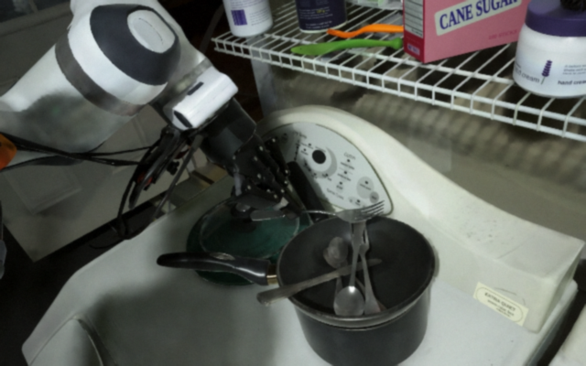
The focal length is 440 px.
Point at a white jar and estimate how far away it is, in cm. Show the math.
Pixel: (537, 71)
Edge pixels: (546, 96), (557, 36)
Size in pixels = √((557 - 546)² + (96 - 36)²) = 61 px
Actual size ≈ 6.4 cm
Distance = focal length · actual size / size in pixels = 440 · 6.4 / 61 = 46.2 cm
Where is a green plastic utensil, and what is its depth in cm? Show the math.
Pixel: (357, 43)
Edge pixels: (291, 50), (402, 42)
Size in pixels = √((402 - 291)² + (50 - 42)²) = 111 px
Actual size ≈ 17.2 cm
Distance = focal length · actual size / size in pixels = 440 · 17.2 / 111 = 68.2 cm
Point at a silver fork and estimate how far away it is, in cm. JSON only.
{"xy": [342, 214], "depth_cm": 58.4}
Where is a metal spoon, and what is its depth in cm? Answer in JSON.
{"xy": [355, 304], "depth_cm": 55.2}
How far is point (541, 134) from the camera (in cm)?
82.1
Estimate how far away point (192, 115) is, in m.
0.45
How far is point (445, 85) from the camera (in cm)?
91.2
